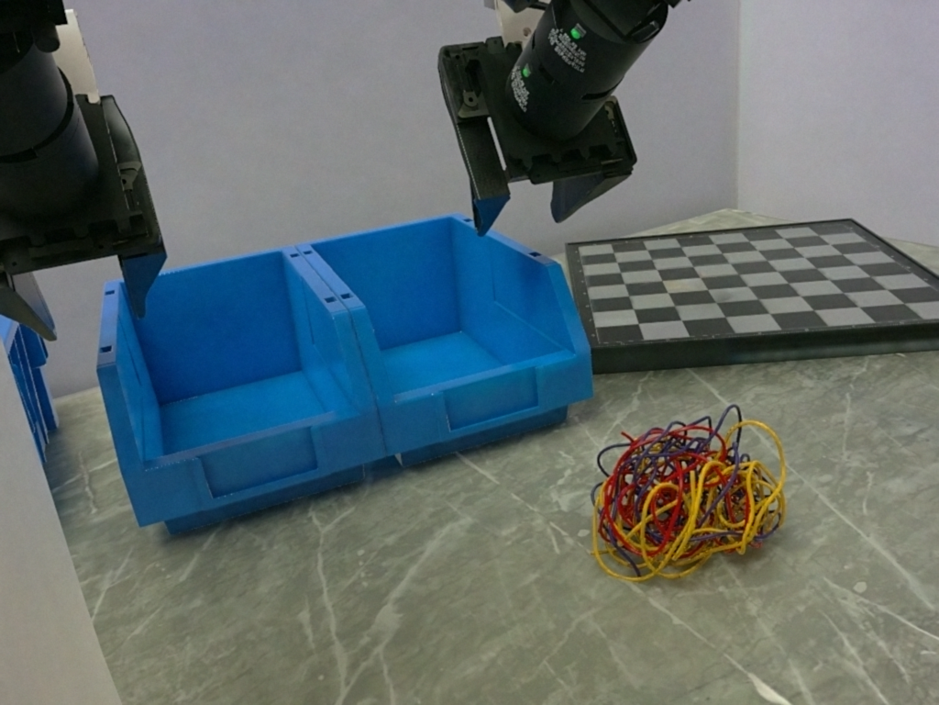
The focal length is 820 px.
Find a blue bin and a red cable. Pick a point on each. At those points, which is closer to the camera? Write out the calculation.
Blue bin: pixel (452, 304), depth ≈ 75.6 cm
Red cable: pixel (667, 537), depth ≈ 40.3 cm
Comparison: 40.3 < 75.6
Closer to the camera: red cable
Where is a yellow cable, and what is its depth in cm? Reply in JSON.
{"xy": [766, 505], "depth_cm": 40.1}
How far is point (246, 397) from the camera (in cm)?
68.3
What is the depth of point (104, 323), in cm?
55.1
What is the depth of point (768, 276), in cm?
76.3
